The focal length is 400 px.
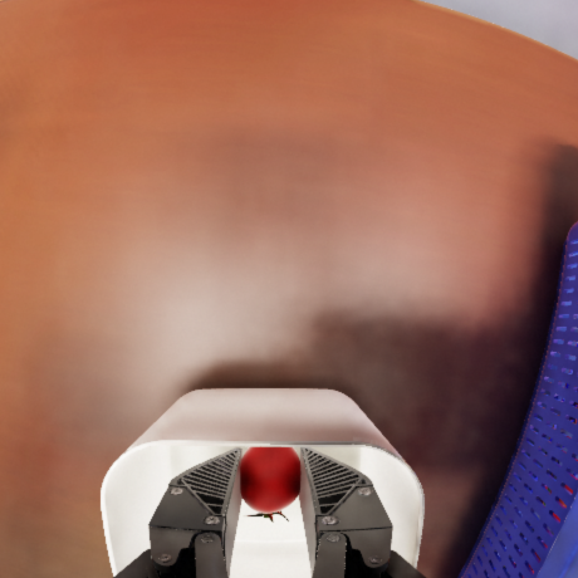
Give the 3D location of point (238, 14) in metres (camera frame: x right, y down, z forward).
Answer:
(-0.030, -0.176, 0.213)

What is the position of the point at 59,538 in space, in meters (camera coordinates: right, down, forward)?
(-0.156, 0.169, 0.204)

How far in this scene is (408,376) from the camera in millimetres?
213

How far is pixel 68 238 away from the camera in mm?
208

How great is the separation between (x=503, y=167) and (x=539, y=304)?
0.287 feet

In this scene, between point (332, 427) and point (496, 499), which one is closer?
point (332, 427)

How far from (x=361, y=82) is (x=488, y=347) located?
0.173 meters

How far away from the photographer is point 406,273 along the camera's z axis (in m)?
0.214

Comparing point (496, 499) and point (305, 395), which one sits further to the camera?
point (496, 499)

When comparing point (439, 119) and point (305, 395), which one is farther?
point (439, 119)

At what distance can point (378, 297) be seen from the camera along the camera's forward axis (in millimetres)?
213

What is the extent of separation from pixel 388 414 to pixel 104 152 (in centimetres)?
22.3

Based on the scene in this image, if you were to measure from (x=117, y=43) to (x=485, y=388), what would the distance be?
12.44 inches

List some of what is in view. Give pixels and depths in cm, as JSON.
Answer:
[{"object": "red grape tomato", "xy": [272, 491], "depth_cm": 15.6}]

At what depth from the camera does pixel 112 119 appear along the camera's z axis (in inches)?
8.25

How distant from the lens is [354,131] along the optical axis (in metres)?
0.214

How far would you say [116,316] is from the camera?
20.8 centimetres

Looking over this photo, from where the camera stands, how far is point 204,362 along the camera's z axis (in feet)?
0.687
